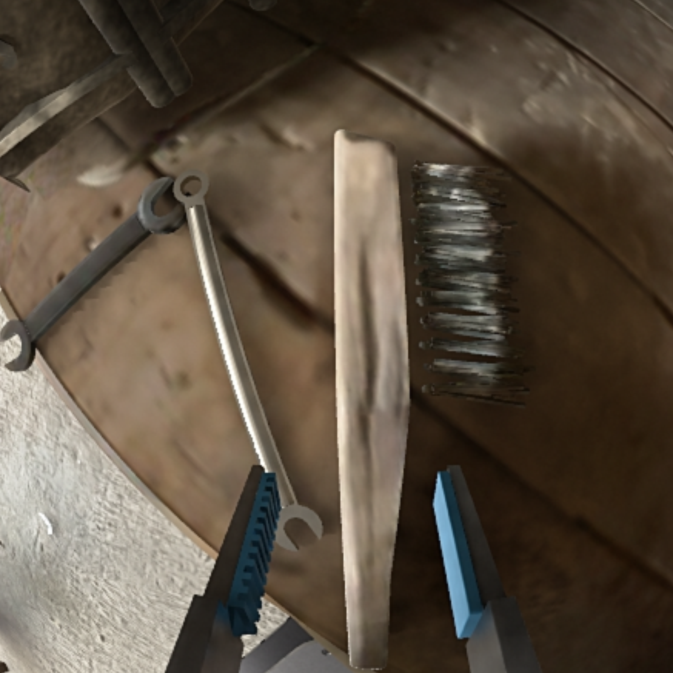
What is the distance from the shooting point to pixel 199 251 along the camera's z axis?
0.528 feet

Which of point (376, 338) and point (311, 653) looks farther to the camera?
point (311, 653)

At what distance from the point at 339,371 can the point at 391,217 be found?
0.058m

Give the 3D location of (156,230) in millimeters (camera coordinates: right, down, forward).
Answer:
(-81, -45, 168)

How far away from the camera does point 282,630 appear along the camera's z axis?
1.927 feet

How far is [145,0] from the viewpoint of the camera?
10.8cm

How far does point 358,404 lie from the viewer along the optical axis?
138mm

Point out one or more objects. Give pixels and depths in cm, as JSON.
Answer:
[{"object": "grey open-end wrench", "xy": [130, 233], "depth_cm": 16.7}, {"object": "silver combination wrench", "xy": [230, 341], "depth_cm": 15.8}, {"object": "wooden wire brush", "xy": [376, 274], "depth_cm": 14.1}]

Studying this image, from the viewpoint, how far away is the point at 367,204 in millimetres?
143

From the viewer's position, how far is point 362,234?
5.61 inches

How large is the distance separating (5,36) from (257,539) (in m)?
0.185

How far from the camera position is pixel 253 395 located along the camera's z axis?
6.20 inches

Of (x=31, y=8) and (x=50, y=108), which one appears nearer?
(x=31, y=8)

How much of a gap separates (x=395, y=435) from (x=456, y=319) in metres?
0.046

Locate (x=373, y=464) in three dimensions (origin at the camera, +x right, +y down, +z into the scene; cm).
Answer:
(1.2, 4.4, 13.6)

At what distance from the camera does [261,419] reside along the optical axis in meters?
0.157

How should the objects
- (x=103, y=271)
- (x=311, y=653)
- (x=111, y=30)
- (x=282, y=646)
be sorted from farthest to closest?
(x=282, y=646) > (x=311, y=653) > (x=103, y=271) > (x=111, y=30)

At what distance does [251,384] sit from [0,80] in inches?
6.59
